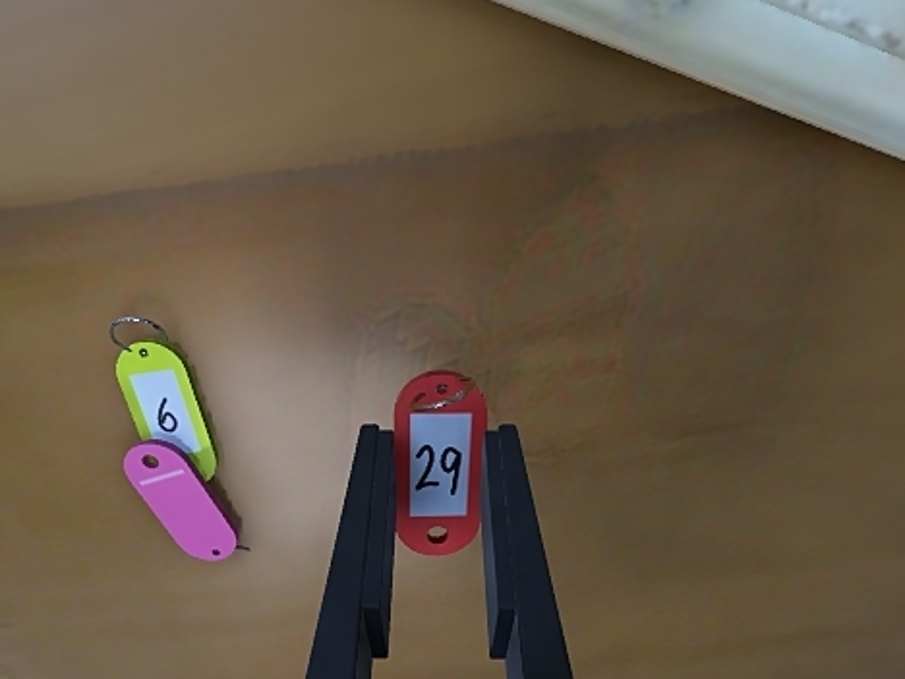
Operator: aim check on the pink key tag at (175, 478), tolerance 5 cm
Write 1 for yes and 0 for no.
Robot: 0
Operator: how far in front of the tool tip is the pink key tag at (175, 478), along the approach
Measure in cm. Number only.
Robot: 2.5
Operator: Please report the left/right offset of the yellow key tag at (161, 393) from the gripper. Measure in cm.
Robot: 8.4 left
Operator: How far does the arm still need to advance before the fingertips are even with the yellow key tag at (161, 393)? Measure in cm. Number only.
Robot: 3.9
